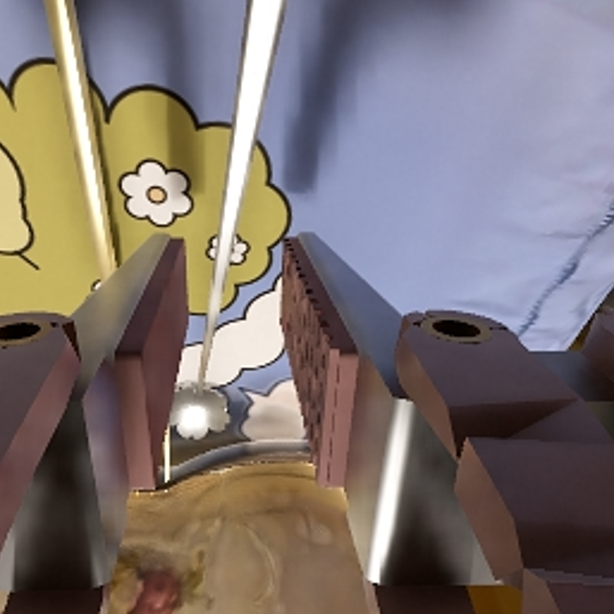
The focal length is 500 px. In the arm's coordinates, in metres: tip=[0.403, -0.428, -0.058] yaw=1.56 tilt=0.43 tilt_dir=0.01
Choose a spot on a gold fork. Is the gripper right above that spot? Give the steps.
Gold fork: pixel (77, 111)
Where the gripper would land: (232, 207)
Offset right in the image ≈ -0.032 m
Offset up in the image ≈ 0.024 m
Image right, in the arm's axes = (cos(yaw), sin(yaw)) = (cos(1.56), sin(1.56)) = (0.011, 1.000)
Image up, in the arm's axes = (-sin(yaw), cos(yaw)) = (-1.000, 0.011)
Move = offset right × image right + offset up × image up = -0.032 × (0.011, 1.000) + 0.024 × (-1.000, 0.011) = (-0.024, -0.032) m
New position = tip + move = (0.403, -0.428) + (-0.024, -0.032) = (0.379, -0.460) m
Length of the move = √((-0.024)² + (-0.032)²) = 0.040 m
Lined up (within 0.02 m)? 0.040 ≥ 0.02, so no
